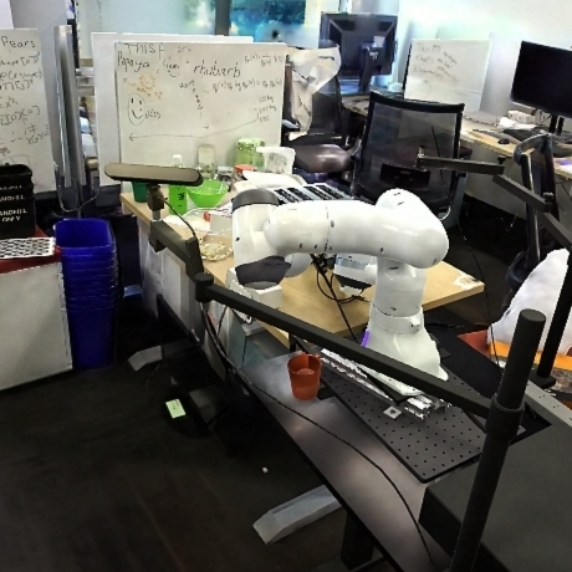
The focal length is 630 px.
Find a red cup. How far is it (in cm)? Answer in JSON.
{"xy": [309, 363], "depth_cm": 143.9}
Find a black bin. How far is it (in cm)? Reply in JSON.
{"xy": [15, 221], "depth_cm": 233.4}
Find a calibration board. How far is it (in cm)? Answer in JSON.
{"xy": [29, 248], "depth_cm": 228.3}
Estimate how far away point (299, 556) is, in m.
1.915
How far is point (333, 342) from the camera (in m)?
0.958
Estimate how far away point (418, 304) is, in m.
1.396
